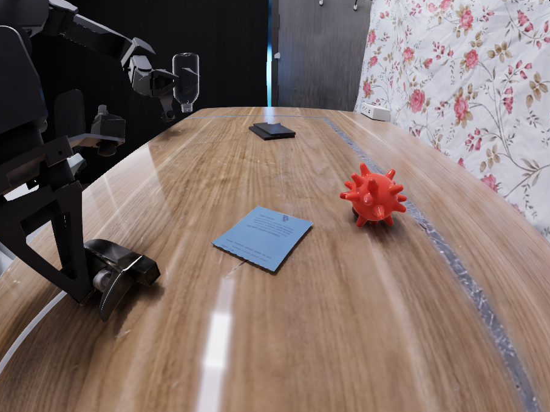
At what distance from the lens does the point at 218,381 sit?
11.0 cm

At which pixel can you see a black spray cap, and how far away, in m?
[118,261], 0.153 m

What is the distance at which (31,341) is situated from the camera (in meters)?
0.10

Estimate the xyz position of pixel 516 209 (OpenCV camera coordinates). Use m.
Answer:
(0.441, 0.000, 0.294)

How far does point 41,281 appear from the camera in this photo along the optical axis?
0.15 metres

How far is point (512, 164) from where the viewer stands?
0.31 meters

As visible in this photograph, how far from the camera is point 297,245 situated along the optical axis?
217mm

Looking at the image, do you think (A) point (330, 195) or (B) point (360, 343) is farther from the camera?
(A) point (330, 195)

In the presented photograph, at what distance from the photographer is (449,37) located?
434 mm

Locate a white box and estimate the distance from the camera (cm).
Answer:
(385, 113), 80.3 cm

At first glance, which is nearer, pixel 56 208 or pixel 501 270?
pixel 56 208

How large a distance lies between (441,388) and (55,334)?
0.27 m

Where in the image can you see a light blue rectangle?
(271, 228)

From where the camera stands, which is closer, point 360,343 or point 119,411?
point 119,411

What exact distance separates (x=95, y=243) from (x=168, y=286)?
77 millimetres

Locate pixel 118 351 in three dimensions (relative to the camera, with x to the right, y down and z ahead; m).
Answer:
(-0.100, 0.093, 0.115)

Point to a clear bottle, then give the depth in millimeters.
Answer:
(185, 88), 471 millimeters

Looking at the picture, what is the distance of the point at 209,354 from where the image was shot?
0.12 m

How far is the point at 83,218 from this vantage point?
0.790ft

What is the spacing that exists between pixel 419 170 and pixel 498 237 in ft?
0.67

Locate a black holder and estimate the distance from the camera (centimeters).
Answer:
(281, 133), 51.0 centimeters

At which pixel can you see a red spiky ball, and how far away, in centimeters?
(373, 201), 21.8 centimeters

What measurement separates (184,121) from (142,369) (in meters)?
0.74
